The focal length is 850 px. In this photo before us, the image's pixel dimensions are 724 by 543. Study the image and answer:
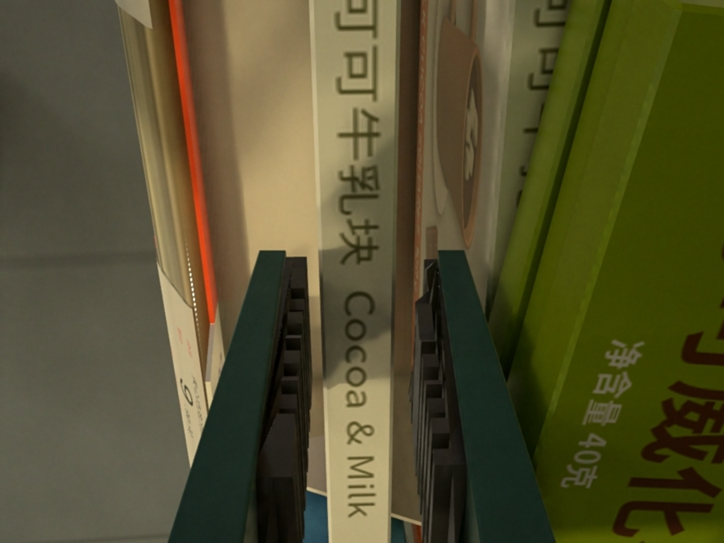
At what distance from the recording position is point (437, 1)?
16.4 centimetres

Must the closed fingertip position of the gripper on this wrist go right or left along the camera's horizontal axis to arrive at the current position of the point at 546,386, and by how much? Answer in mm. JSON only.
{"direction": "right", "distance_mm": 23}

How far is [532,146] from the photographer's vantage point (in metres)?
0.118

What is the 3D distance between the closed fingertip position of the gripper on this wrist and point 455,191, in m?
0.034

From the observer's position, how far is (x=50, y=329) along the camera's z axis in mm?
1761

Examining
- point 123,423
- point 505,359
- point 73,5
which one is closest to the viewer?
point 505,359

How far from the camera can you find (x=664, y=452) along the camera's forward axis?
0.109 metres

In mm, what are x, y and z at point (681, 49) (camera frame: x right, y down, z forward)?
(30, -21, 81)

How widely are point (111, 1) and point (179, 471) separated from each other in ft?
3.548

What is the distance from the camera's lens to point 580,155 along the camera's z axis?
10.5 centimetres

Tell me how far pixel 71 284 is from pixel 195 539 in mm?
1721

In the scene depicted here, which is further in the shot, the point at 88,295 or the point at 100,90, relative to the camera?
the point at 88,295

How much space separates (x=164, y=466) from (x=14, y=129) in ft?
2.822

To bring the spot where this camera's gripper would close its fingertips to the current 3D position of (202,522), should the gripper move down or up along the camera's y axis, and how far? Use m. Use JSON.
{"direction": "down", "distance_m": 0.017}

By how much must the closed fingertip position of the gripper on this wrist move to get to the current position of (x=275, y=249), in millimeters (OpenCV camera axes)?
(-22, -13, 84)

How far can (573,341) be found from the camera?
3.89 inches

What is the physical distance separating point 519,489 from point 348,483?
0.067 m

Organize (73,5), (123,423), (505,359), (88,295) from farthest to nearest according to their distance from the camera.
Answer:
1. (123,423)
2. (88,295)
3. (73,5)
4. (505,359)

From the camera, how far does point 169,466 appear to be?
198.4 centimetres

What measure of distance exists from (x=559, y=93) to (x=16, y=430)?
1989mm

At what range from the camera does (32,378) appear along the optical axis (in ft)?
5.981

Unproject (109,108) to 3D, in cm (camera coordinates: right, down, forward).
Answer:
(-45.0, -29.1, 152.2)

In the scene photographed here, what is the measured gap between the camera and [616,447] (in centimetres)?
10.8

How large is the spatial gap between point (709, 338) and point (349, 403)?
61 mm

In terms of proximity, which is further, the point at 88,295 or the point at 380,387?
the point at 88,295

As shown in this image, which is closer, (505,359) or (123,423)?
(505,359)

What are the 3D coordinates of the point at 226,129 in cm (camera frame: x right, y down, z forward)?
(-3.2, -3.3, 20.0)
